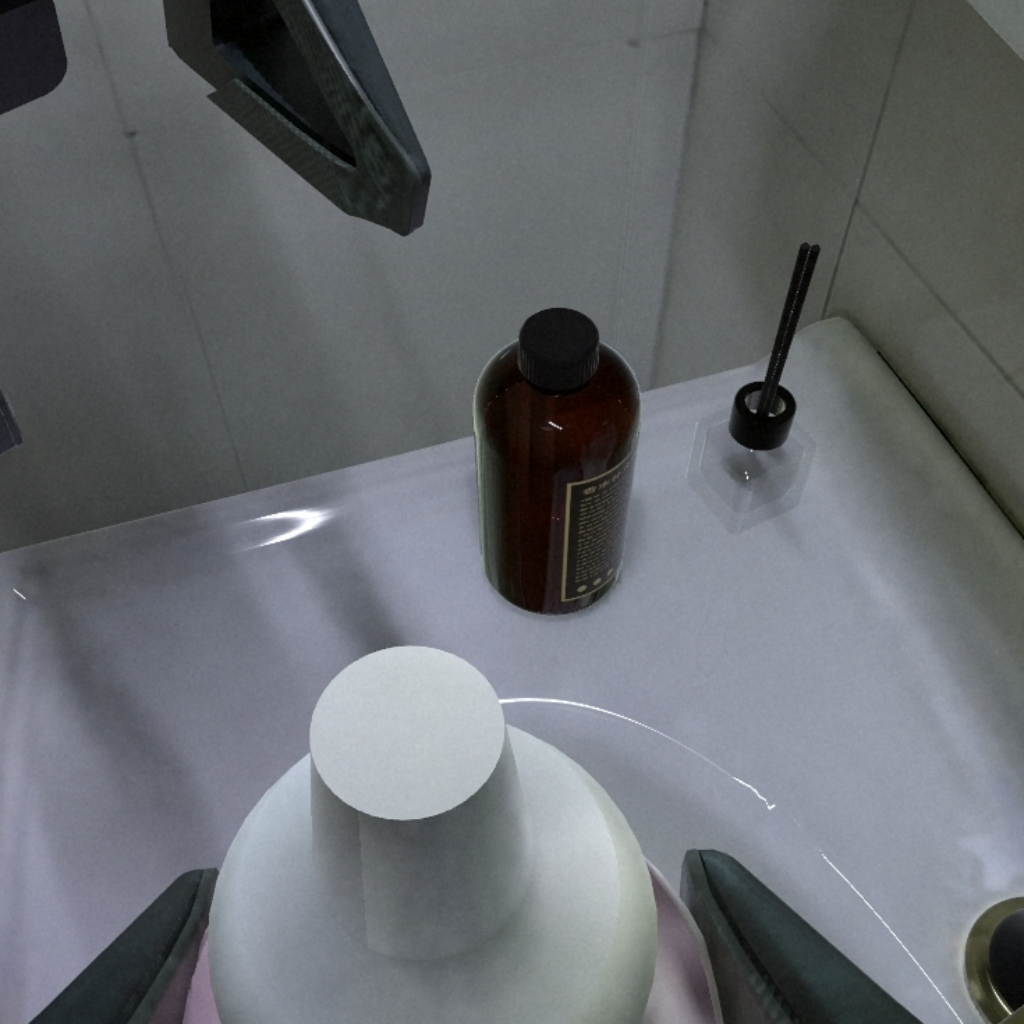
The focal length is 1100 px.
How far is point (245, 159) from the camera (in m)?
0.649
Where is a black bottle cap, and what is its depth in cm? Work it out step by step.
Position in the image: (567, 342)
Edge pixels: (558, 308), (558, 389)
Size in the image = 389 - 308 = 81 px
Actual size ~ 3.3 cm
Distance = focal length * actual size / size in the image = 1100 * 3.3 / 81 = 44.8 cm
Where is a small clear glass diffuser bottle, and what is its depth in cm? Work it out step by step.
Position in the image: (764, 450)
Edge pixels: (701, 500), (798, 423)
Size in the image = sqrt((798 - 701)**2 + (500 - 423)**2) = 124 px
Actual size ~ 6.2 cm
Distance = focal length * actual size / size in the image = 1100 * 6.2 / 124 = 55.0 cm
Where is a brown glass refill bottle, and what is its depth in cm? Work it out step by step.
Position in the image: (551, 527)
Edge pixels: (476, 477), (633, 477)
Size in the image = 633 - 476 = 157 px
Actual size ~ 6.7 cm
Distance = focal length * actual size / size in the image = 1100 * 6.7 / 157 = 46.9 cm
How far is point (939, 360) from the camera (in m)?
0.526
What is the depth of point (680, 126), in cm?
72.1
